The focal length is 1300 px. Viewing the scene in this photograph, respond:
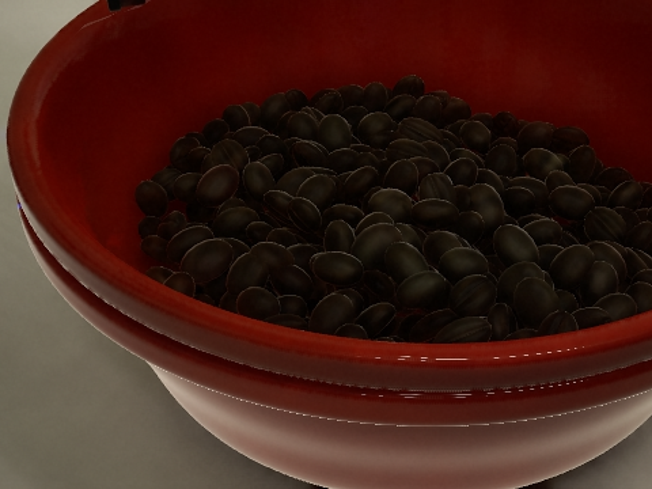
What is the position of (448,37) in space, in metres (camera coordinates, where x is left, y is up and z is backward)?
(-0.031, 0.053, -0.330)

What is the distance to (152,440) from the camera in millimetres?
277

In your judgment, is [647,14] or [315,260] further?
[647,14]

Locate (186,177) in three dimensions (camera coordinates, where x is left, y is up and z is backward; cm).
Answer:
(3.1, 1.5, -29.2)

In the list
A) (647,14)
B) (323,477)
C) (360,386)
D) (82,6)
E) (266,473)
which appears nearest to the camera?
(360,386)

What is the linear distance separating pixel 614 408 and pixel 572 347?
33 mm

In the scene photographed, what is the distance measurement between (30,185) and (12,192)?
0.401 feet

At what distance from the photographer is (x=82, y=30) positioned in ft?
0.935

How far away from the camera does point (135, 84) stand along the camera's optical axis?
0.298 m

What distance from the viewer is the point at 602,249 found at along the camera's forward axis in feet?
0.849

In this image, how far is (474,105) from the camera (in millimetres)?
332

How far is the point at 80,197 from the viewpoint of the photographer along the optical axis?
264mm

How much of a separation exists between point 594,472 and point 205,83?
0.130 meters

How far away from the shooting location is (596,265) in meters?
0.254

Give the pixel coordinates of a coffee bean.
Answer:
[198, 265]

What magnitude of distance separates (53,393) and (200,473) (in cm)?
4.3

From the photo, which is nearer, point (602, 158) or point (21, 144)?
point (21, 144)

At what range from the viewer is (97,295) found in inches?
8.69
